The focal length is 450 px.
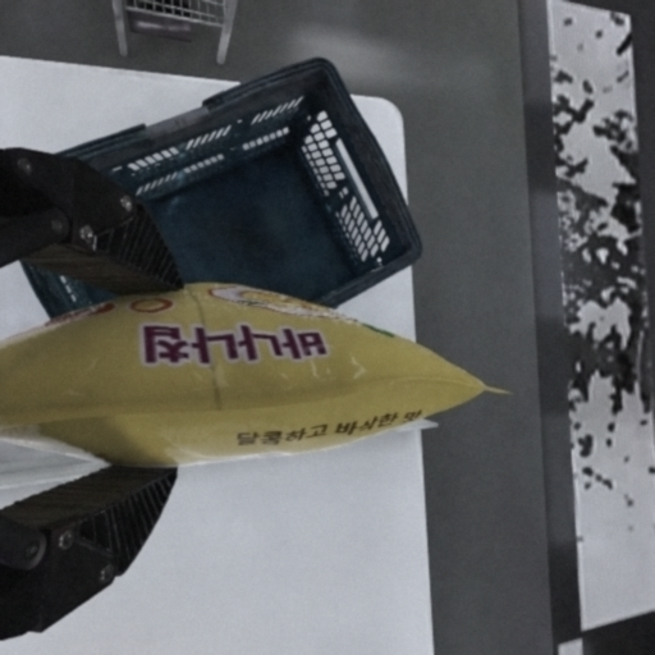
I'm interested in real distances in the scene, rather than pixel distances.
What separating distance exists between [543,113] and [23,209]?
187.6cm

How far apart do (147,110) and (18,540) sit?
0.519 meters

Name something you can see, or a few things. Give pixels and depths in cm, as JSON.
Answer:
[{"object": "dark blue crate", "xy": [292, 233], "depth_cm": 54.4}, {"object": "white wire rack", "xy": [119, 22], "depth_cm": 108.4}, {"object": "yellow snack bag", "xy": [184, 410], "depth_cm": 12.0}]

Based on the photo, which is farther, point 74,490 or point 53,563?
point 74,490

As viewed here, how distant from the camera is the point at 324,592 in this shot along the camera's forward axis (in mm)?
540

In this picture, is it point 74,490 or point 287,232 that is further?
point 287,232

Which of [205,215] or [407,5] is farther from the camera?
[407,5]

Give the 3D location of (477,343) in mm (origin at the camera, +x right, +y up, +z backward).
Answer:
(499, -53, -1491)

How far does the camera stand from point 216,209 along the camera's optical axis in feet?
1.704

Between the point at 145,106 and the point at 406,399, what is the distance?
0.500m

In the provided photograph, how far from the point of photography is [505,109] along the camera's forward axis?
1565 millimetres

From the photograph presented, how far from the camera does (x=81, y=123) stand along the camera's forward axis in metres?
0.487

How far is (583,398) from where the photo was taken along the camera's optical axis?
1.608m

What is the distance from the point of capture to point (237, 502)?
0.515 m

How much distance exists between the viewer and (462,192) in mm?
1499

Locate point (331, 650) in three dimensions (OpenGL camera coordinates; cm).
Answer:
(0.5, -38.8, -53.9)

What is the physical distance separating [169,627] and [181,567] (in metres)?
0.063

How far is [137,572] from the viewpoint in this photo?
1.581ft
